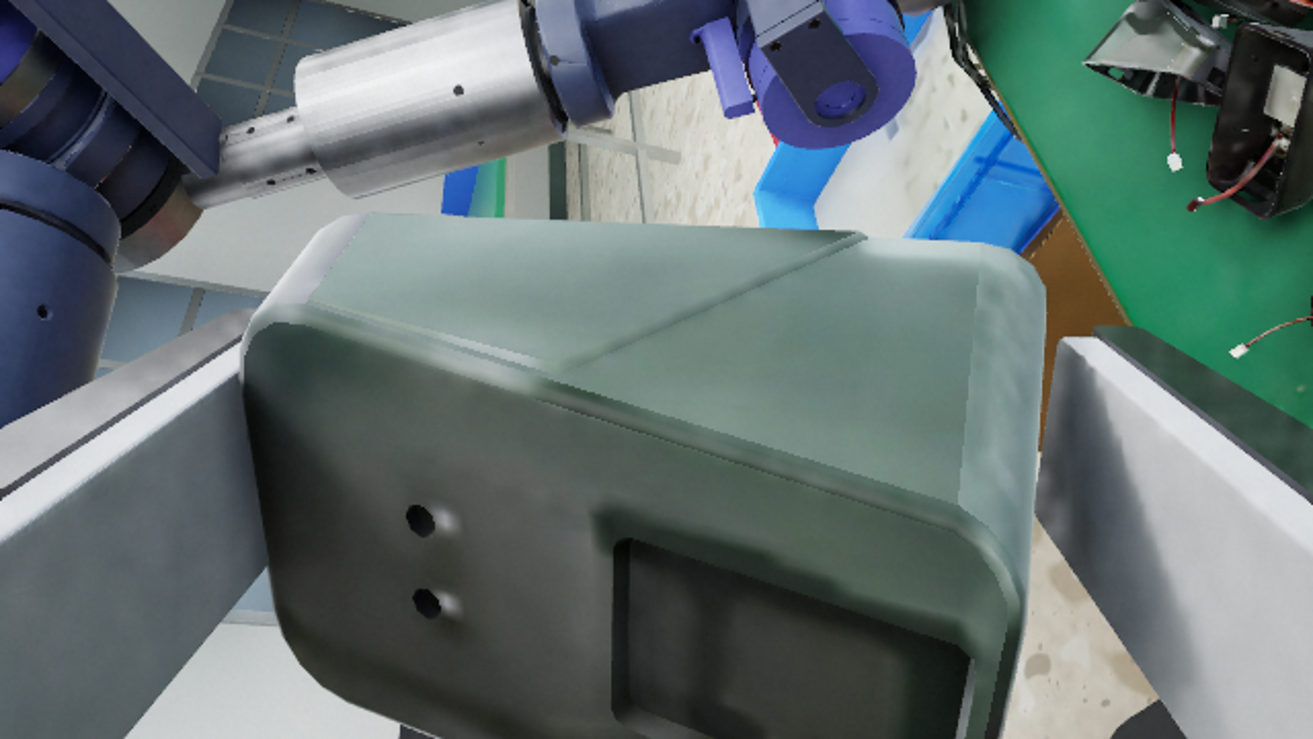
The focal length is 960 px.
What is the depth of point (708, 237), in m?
0.080
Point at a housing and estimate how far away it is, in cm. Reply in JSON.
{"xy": [1268, 107], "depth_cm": 36.8}
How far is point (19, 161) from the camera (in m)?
0.426
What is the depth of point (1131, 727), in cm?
82.4
